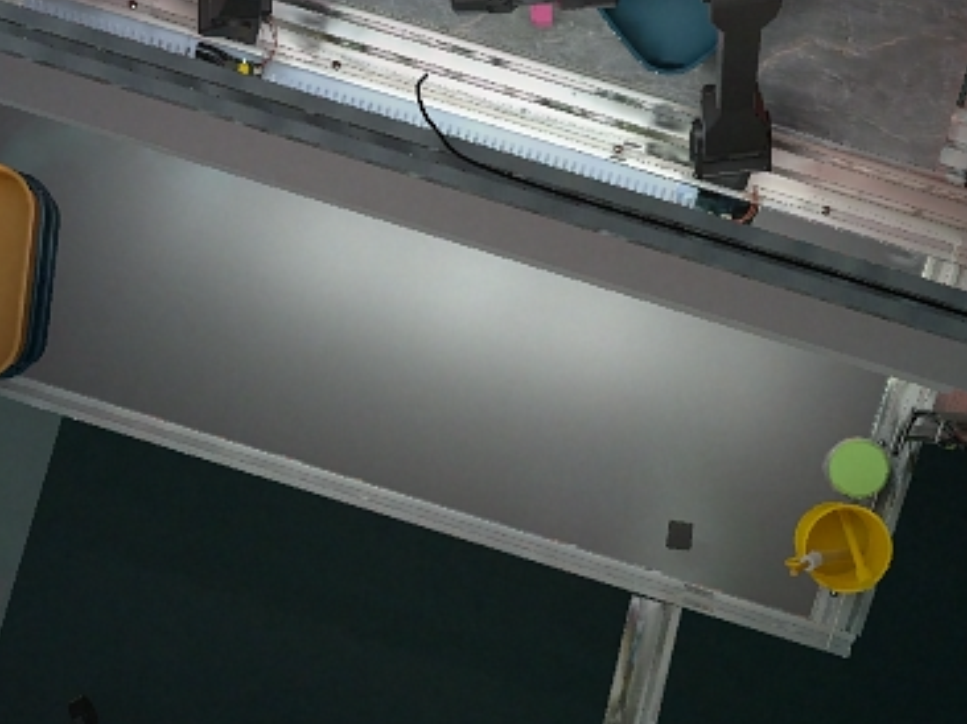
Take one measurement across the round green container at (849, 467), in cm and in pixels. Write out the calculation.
Real size: about 7.4 cm
Edges: (824, 467), (889, 467)
Size in pixels = 889 - 824 = 65 px
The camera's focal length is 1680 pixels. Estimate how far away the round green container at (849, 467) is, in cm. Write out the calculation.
Distance from the camera = focal length * real size / size in pixels = 1680 * 7.4 / 65 = 191.3 cm
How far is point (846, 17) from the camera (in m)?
1.975
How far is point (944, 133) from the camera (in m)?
1.974
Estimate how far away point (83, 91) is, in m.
1.121
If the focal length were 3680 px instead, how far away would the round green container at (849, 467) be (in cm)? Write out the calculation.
Distance from the camera = focal length * real size / size in pixels = 3680 * 7.4 / 65 = 419.0 cm
